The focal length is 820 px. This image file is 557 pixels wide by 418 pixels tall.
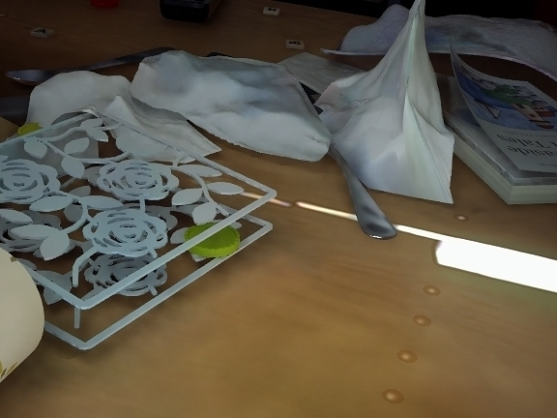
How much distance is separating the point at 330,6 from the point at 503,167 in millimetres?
686

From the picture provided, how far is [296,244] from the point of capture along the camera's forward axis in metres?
0.505

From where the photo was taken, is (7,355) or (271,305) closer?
(7,355)

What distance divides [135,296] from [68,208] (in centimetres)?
9.4

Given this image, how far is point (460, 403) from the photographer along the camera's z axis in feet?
1.280

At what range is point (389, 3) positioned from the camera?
1.197 m

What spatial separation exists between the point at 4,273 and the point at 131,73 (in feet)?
1.398

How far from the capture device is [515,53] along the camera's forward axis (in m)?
0.737

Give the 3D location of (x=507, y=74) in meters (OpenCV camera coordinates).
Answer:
(0.238, -0.140, 0.855)

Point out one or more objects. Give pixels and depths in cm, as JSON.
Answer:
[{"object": "metal utensil", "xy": [378, 226], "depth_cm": 52.9}, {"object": "rose-patterned openwork panel", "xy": [15, 167], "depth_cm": 47.3}, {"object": "napkin", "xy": [181, 78], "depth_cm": 63.8}, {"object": "paperback", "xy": [527, 145], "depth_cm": 61.5}]

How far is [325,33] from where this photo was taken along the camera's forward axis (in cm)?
92.2

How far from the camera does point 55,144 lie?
0.532 meters

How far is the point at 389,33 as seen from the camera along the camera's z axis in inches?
32.99

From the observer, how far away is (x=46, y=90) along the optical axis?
1.966 ft

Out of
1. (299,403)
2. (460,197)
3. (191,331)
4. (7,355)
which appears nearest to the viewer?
(7,355)

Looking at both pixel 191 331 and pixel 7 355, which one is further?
pixel 191 331

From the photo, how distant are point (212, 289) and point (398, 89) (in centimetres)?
24.0

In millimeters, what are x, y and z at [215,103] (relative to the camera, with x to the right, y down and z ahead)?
(-49, -82, 633)
